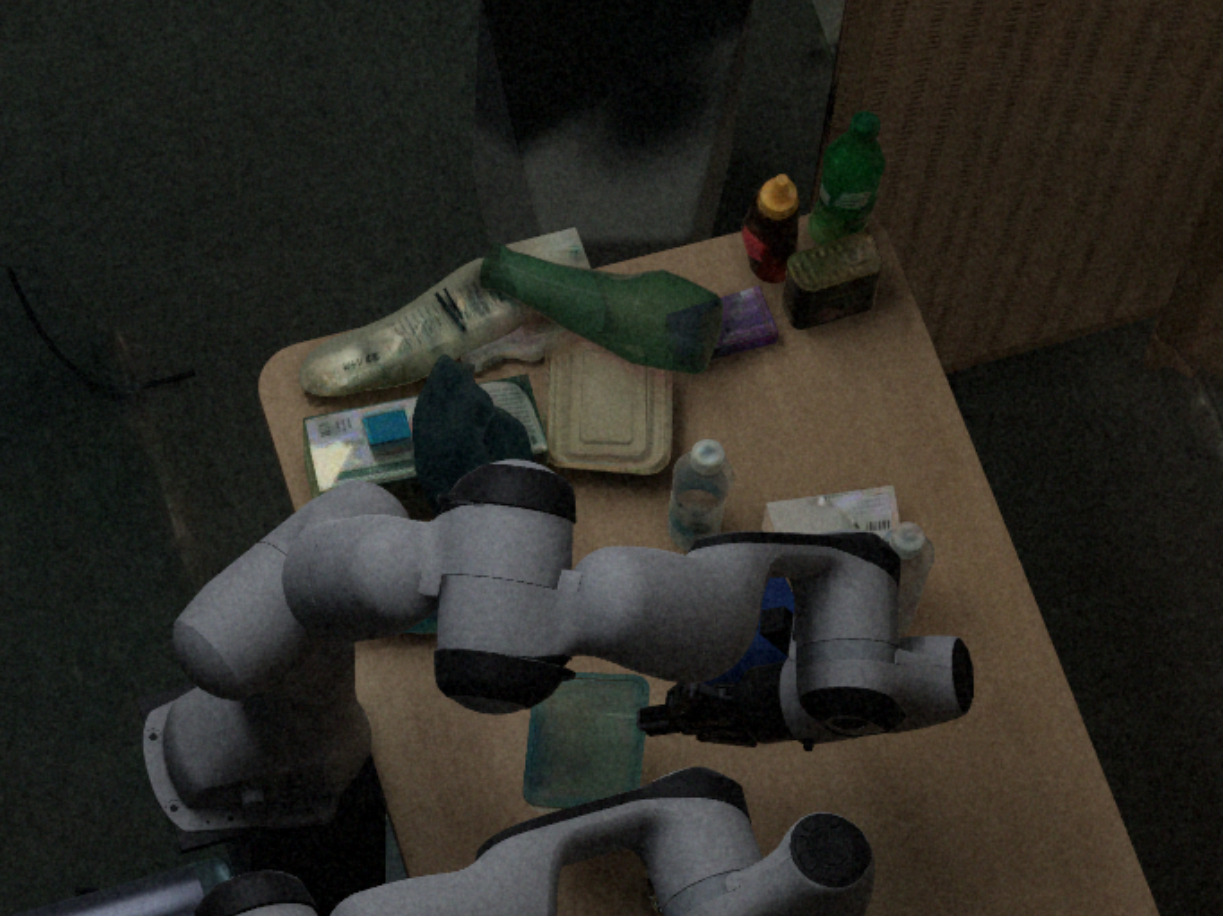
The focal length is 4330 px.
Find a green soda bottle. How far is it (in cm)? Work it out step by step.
Pixel: (852, 162)
Opposite edges: (820, 184), (876, 199)
Apparent size = sqrt((876 - 820)^2 + (199 - 184)^2) = 58 px
Real size ≈ 6.1 cm
Distance from the camera = focal length * real size / apparent size = 4330 * 6.1 / 58 = 455.4 cm
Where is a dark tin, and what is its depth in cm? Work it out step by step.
Pixel: (847, 262)
Opposite edges: (782, 298), (882, 265)
Apparent size = sqrt((882 - 782)^2 + (298 - 265)^2) = 105 px
Real size ≈ 11.5 cm
Distance from the camera = focal length * real size / apparent size = 4330 * 11.5 / 105 = 474.2 cm
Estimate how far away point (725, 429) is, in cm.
448.3
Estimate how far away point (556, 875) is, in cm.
354.0
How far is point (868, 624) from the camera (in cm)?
393.5
